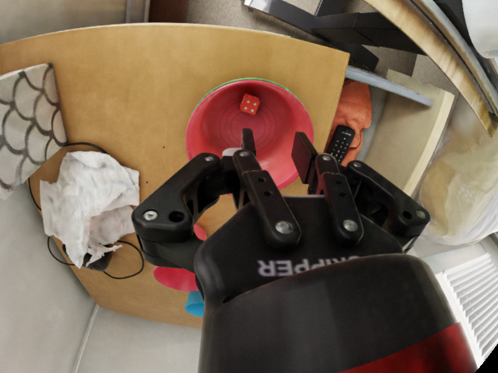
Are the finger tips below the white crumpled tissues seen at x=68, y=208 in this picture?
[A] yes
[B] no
B
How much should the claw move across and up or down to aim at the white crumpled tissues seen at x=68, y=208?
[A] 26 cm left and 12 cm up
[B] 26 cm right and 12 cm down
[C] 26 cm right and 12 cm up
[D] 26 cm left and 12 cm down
D
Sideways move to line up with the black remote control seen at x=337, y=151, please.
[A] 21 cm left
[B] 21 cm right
B
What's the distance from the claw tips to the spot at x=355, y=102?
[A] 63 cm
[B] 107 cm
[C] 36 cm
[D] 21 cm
C
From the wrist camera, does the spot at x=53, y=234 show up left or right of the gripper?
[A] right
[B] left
B
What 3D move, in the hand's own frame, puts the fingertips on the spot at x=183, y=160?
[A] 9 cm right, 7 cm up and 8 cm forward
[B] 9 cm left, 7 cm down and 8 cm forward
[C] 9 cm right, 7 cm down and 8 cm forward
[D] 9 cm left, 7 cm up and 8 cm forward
B
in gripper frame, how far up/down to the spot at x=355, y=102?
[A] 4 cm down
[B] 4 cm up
A
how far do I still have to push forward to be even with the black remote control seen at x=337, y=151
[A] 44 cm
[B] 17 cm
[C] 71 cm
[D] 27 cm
D
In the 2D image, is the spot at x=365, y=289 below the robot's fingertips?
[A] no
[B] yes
B
